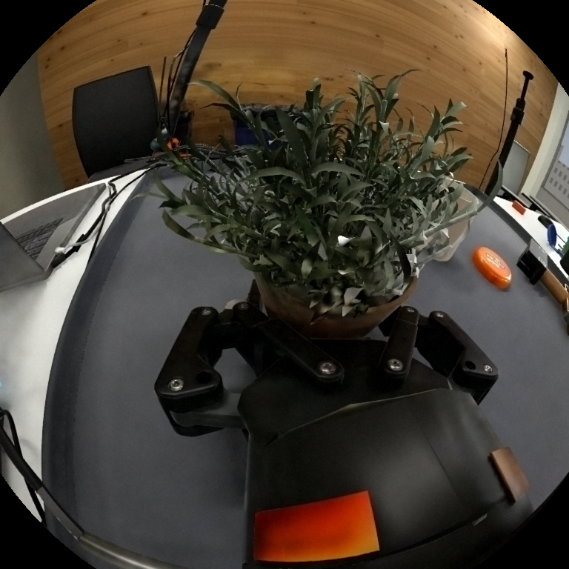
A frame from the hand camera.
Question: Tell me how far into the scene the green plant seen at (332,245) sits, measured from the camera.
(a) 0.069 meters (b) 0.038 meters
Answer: a

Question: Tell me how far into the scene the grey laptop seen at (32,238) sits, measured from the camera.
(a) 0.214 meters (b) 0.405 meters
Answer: a

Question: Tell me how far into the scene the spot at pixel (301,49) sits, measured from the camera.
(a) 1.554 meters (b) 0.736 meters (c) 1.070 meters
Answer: c

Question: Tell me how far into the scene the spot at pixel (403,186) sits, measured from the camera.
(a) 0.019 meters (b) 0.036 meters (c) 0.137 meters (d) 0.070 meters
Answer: d

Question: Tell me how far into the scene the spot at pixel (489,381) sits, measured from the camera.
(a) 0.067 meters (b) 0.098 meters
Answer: a

